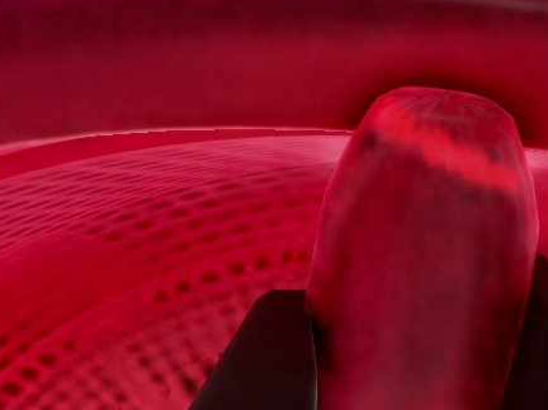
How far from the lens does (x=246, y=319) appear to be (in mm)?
83

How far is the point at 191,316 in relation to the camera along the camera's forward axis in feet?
0.594

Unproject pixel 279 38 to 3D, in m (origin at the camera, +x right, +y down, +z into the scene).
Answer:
(0.000, -0.009, 0.072)

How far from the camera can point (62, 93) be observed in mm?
75

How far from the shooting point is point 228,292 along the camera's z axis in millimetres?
178

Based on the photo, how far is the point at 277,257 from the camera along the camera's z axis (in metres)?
0.173

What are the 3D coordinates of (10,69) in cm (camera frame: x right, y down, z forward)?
(-1.5, -0.8, 7.5)

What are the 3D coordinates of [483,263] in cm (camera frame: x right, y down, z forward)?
(1.2, 0.3, 7.2)

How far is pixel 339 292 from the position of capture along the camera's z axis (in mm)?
78

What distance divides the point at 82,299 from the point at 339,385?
9.4 centimetres

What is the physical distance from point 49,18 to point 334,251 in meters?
0.021

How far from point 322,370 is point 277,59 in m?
0.023

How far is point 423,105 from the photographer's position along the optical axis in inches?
2.61

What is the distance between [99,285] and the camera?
0.173 m

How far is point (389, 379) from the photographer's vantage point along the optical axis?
84 mm

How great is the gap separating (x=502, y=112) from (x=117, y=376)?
129 millimetres
